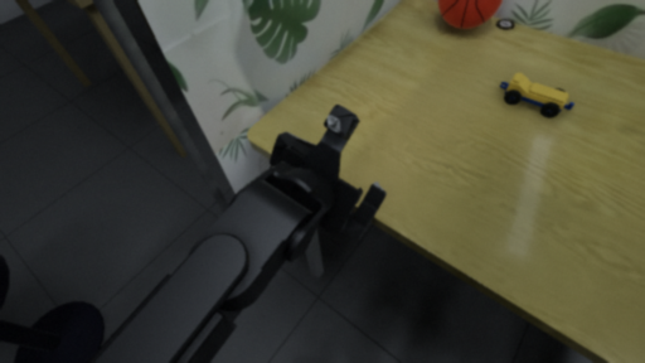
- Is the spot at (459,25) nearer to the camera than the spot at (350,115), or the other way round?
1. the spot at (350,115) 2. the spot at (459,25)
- 1. the spot at (350,115)
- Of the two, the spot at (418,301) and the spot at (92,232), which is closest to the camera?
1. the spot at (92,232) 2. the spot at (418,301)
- 2. the spot at (418,301)
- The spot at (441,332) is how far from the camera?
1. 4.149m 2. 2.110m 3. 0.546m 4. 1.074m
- 4. 1.074m
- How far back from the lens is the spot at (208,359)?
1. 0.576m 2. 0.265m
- 2. 0.265m
